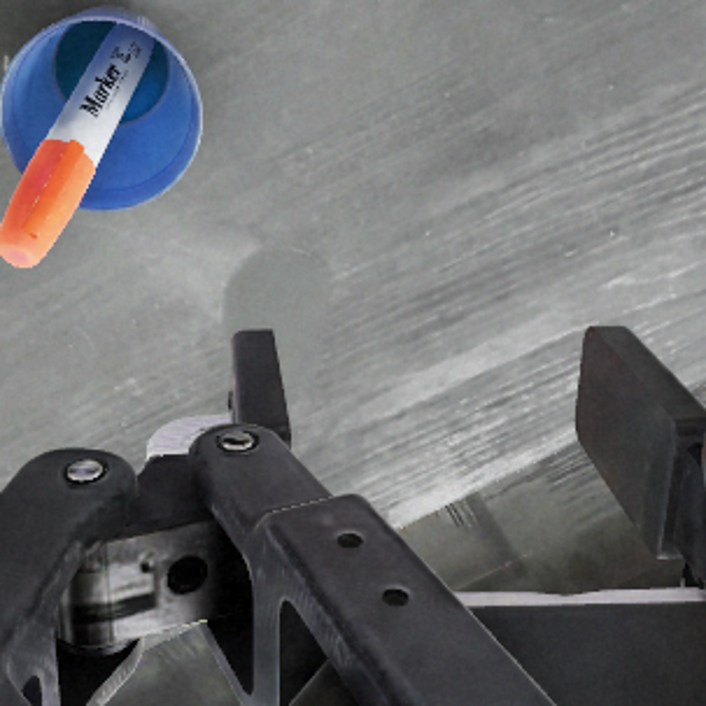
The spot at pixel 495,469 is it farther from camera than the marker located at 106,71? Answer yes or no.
yes
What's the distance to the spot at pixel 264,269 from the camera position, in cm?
48 centimetres
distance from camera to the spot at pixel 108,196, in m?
0.38 metres
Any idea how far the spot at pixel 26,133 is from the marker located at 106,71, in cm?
4 centimetres
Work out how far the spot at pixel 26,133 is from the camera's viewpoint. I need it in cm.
37 centimetres
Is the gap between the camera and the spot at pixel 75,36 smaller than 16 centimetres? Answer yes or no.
no
